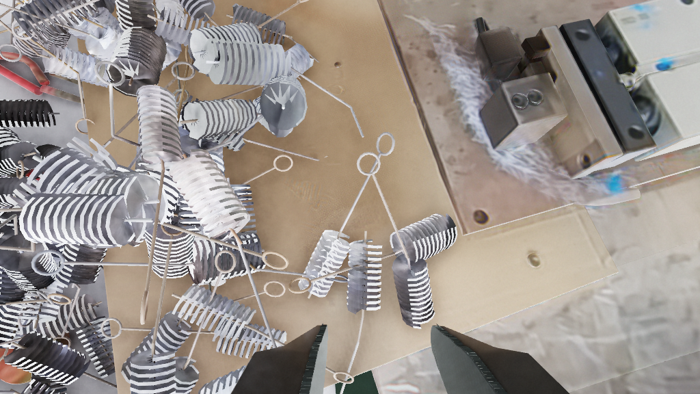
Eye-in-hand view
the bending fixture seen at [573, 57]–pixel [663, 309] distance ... 17.4 centimeters
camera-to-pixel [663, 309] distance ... 23.2 centimeters
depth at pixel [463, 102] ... 26.0 centimeters
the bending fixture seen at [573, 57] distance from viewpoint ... 23.1 centimeters
